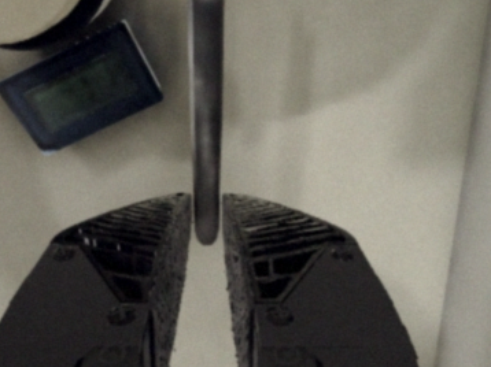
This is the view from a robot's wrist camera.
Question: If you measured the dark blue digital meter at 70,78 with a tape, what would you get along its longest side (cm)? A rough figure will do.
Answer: The length of the dark blue digital meter at 70,78 is about 5 cm.

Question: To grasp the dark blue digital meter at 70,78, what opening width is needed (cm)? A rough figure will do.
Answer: Width-wise, the dark blue digital meter at 70,78 comes in at 3 cm.

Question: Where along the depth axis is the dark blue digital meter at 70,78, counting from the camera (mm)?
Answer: The camera is separated from the dark blue digital meter at 70,78 by 142 mm.

